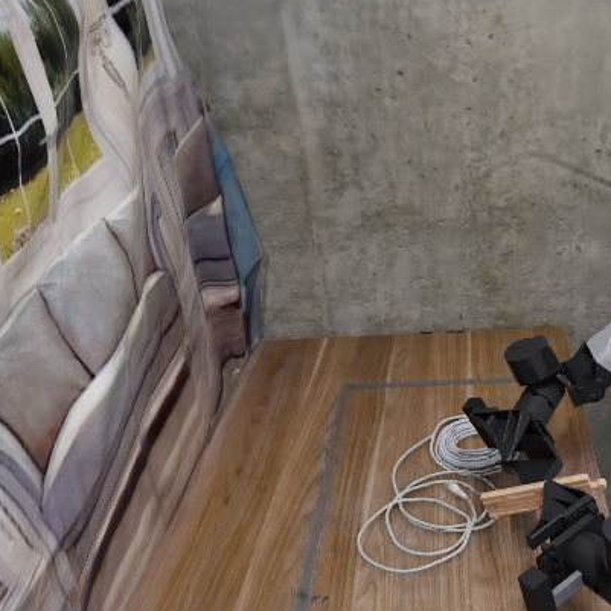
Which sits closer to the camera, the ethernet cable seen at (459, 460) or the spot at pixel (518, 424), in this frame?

the spot at pixel (518, 424)

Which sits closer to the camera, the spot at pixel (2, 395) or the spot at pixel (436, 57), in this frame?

the spot at pixel (2, 395)

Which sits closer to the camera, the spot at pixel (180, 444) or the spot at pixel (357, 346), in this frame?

the spot at pixel (180, 444)

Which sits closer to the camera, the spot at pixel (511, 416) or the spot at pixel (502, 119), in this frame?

the spot at pixel (511, 416)

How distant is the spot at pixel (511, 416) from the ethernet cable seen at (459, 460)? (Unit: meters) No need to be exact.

about 0.3 meters

